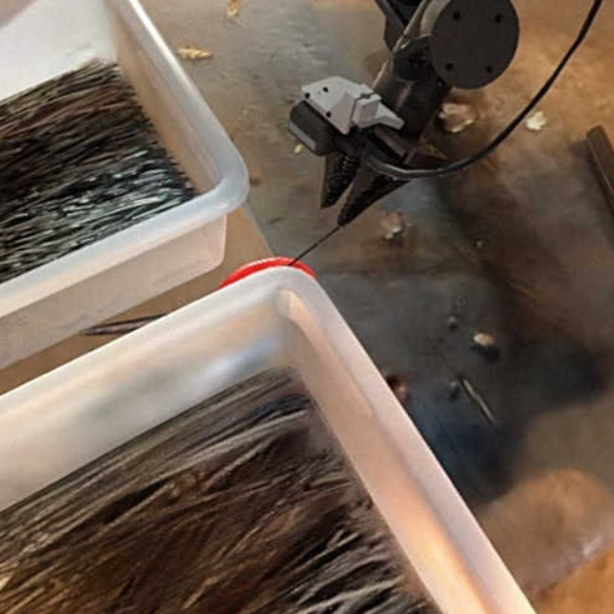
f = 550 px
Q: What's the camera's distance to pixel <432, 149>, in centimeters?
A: 48.6 centimetres
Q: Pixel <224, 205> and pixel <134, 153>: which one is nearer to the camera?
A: pixel <224, 205>
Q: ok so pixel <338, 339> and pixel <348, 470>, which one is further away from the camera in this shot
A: pixel <348, 470>
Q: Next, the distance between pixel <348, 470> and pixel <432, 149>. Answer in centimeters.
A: 28.4 centimetres
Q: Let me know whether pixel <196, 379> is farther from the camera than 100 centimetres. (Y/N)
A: N
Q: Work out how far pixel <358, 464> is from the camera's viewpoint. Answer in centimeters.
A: 43.4 centimetres
